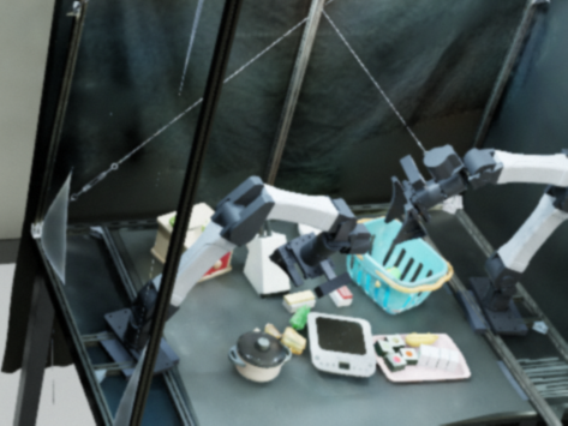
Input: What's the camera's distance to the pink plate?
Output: 2.92 m
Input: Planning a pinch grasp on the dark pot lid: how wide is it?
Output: 0.11 m
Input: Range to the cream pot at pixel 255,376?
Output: 2.79 m
